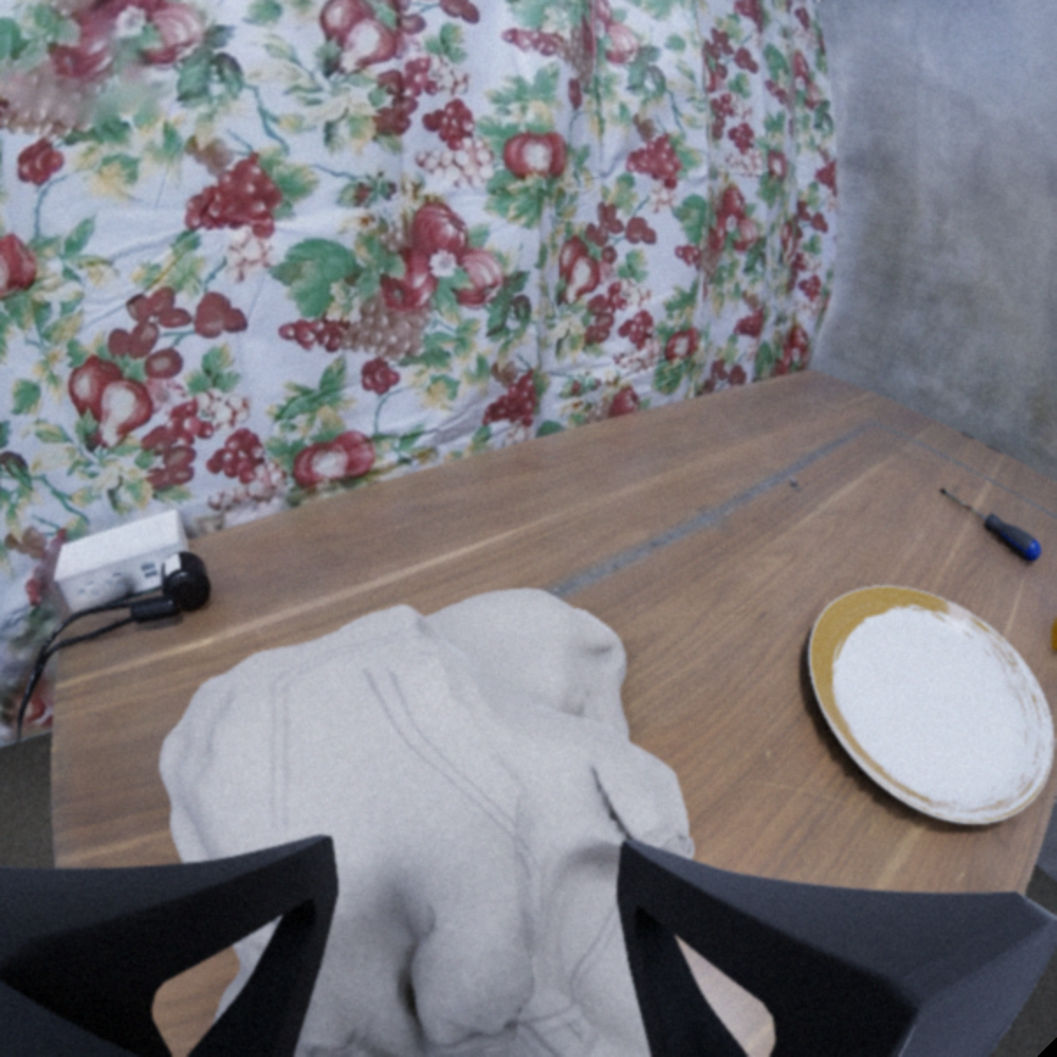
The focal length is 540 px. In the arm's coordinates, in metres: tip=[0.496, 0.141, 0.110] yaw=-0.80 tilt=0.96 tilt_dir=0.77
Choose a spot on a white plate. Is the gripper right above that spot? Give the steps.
White plate: pixel (968, 735)
Spot straight below the gripper: (481, 932)
Error right in the image: about 0.384 m
Error up in the image: about 0.108 m
Image right, in the arm's axes = (cos(yaw), sin(yaw)) = (cos(-0.80), sin(-0.80)) = (0.697, -0.717)
Image up, in the arm's axes = (-sin(yaw), cos(yaw)) = (0.717, 0.697)
Move = error right * image right + error up * image up = 0.384 * (0.697, -0.717) + 0.108 * (0.717, 0.697) = (0.345, -0.200) m
Goal = tip + move = (0.496, 0.141) + (0.345, -0.200) = (0.841, -0.059) m
Distance to move = sqrt(0.345^2 + (-0.200)^2) = 0.399 m
Lined up (within 0.02 m)? 0.399 >= 0.02, so no
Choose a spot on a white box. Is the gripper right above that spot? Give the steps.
White box: pixel (172, 568)
Spot straight below the gripper: (481, 932)
Error right in the image: about -0.278 m
Error up in the image: about 0.280 m
Image right, in the arm's axes = (cos(yaw), sin(yaw)) = (cos(-0.80), sin(-0.80)) = (0.697, -0.717)
Image up, in the arm's axes = (-sin(yaw), cos(yaw)) = (0.717, 0.697)
Move = error right * image right + error up * image up = -0.278 * (0.697, -0.717) + 0.280 * (0.717, 0.697) = (0.007, 0.394) m
Goal = tip + move = (0.496, 0.141) + (0.007, 0.394) = (0.503, 0.535) m
Distance to move = sqrt(0.007^2 + 0.394^2) = 0.394 m
Lined up (within 0.02 m)? 0.394 >= 0.02, so no
